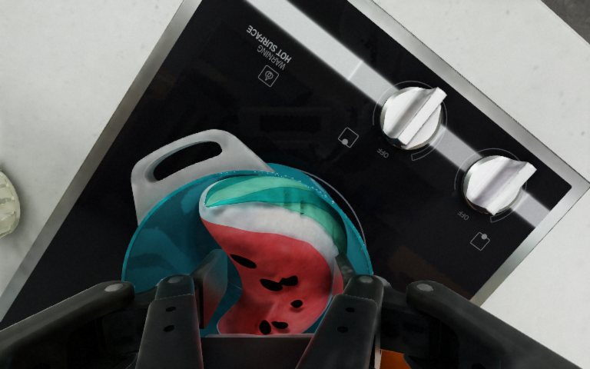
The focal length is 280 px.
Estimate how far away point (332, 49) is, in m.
0.18
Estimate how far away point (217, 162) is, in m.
0.12
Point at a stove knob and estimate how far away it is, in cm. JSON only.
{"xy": [487, 190], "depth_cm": 18.8}
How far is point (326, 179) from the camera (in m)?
0.20
